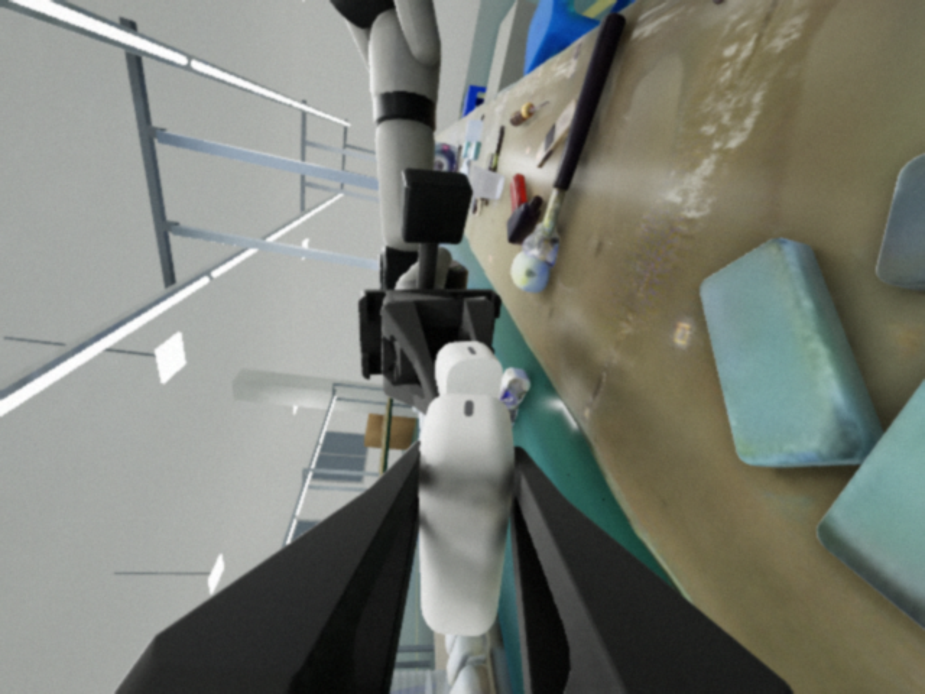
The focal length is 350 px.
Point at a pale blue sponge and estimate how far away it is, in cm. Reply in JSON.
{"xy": [804, 405], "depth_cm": 12.3}
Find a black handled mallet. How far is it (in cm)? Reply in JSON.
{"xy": [532, 268], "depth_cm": 36.4}
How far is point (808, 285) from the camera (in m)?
0.131
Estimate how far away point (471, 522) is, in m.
0.097
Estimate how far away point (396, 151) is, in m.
0.347
